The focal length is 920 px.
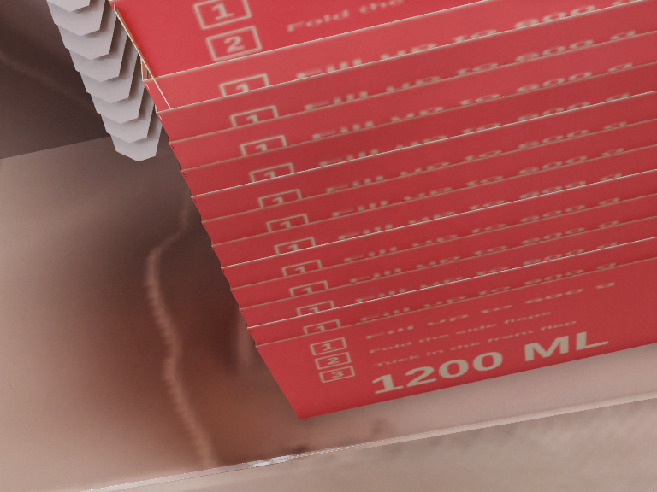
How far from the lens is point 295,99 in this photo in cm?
27.6

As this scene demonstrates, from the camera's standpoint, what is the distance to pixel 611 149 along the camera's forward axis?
308 mm

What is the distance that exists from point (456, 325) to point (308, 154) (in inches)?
4.56

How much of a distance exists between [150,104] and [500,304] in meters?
0.185

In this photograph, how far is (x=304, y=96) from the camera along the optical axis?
27.5cm

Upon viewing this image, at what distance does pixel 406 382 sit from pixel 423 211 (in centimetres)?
11.1

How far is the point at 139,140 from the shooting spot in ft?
1.428

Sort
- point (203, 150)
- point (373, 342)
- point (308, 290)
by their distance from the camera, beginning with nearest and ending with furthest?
point (203, 150)
point (308, 290)
point (373, 342)

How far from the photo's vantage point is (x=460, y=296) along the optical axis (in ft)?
1.172

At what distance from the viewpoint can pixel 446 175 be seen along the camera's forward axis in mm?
307

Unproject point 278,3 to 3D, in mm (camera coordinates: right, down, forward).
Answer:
(-14, -66, 249)

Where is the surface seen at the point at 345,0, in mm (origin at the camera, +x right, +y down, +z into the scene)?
(5, -67, 251)

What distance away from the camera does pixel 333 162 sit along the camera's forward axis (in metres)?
0.297

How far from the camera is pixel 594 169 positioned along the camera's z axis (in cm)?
31.4

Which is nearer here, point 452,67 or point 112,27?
point 452,67

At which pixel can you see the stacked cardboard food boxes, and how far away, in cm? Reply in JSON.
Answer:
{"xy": [313, 284], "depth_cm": 34.0}

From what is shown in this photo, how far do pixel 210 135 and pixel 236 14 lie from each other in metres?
0.045

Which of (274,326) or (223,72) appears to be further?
(274,326)
